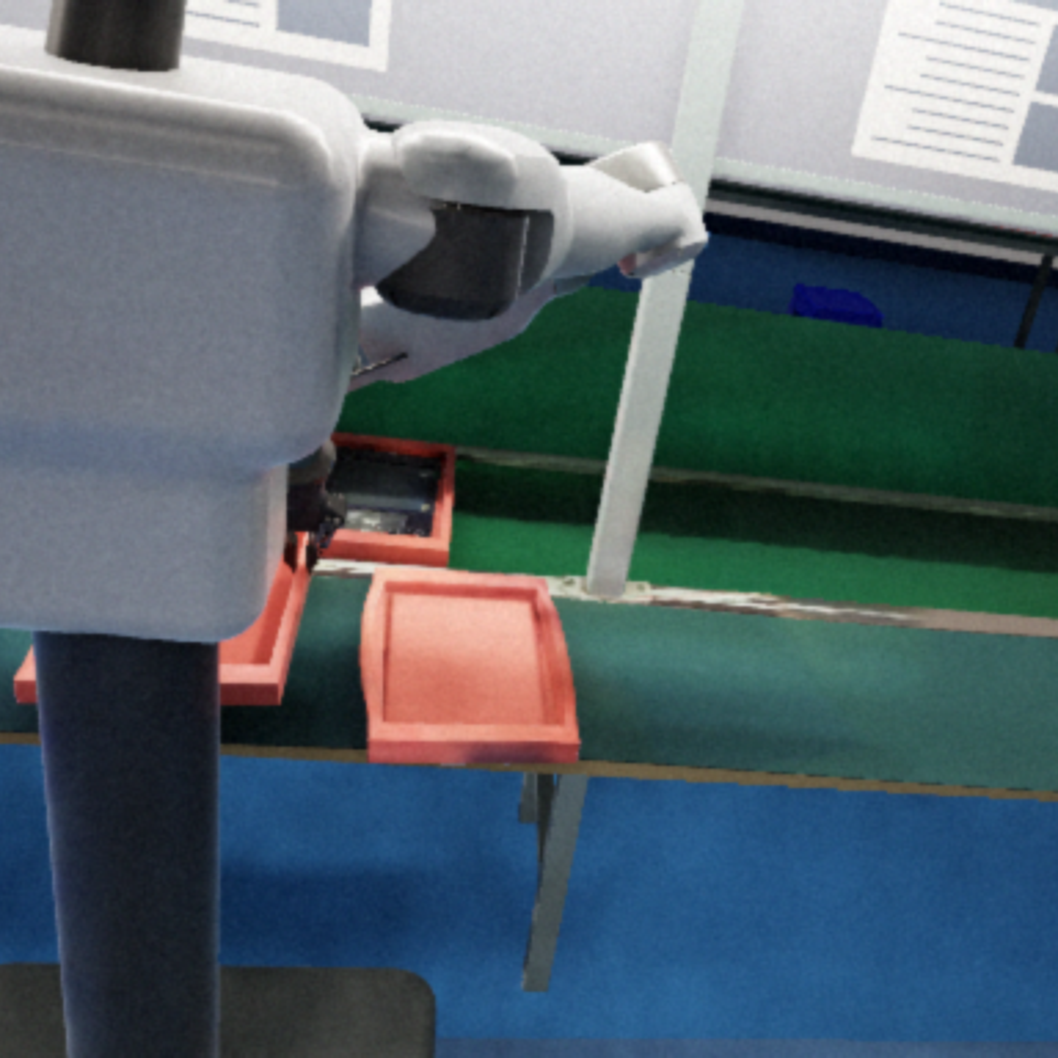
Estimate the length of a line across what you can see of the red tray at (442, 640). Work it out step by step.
Physical size ≈ 22.7 cm
Edges: (360, 665), (569, 665)
Size in pixels = 569 − 360 = 209 px
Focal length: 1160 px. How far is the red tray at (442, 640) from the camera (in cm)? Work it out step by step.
Depth = focal length × physical size / size in pixels = 1160 × 22.7 / 209 = 126.0 cm
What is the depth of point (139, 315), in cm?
68.0
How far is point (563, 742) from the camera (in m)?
1.188
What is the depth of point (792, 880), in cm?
217.6
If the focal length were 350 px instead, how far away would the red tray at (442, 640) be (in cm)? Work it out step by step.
Depth = focal length × physical size / size in pixels = 350 × 22.7 / 209 = 38.0 cm
